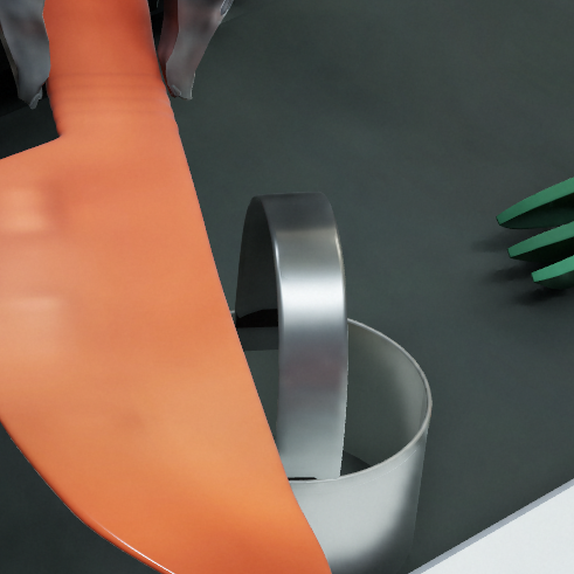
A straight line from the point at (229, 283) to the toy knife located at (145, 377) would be 19.7 cm long.
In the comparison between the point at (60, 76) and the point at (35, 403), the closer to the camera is the point at (35, 403).
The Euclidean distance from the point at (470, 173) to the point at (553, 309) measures 5.6 cm.
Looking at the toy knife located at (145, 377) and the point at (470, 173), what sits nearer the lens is the toy knife located at (145, 377).
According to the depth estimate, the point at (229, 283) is 57.2 cm from the camera.
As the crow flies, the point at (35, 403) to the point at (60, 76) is 9.1 cm.
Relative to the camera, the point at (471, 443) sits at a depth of 53.2 cm.
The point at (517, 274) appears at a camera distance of 58.3 cm.
